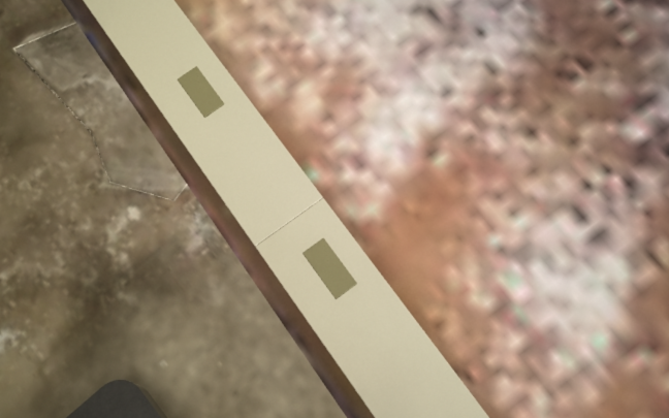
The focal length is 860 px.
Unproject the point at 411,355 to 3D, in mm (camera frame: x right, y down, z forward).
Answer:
(11, 21, 124)

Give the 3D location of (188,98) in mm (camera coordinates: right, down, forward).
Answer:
(-24, -18, 143)

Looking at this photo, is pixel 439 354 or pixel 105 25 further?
pixel 105 25

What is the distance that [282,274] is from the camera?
130mm

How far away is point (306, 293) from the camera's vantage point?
129 millimetres

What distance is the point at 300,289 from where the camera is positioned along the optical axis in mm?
129

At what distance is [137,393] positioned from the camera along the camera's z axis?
0.902 meters

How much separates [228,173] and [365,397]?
42 mm

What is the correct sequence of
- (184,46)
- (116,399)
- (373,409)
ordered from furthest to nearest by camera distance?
(116,399) → (184,46) → (373,409)

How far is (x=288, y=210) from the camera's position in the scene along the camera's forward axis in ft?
0.438

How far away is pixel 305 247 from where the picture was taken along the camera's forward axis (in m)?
0.131

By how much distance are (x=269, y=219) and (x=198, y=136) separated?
1.9 centimetres

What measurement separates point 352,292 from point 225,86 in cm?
4.2

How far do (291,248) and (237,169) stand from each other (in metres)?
0.016

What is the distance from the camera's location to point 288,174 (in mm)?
136

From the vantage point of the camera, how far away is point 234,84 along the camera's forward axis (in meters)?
0.142

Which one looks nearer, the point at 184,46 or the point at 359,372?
the point at 359,372
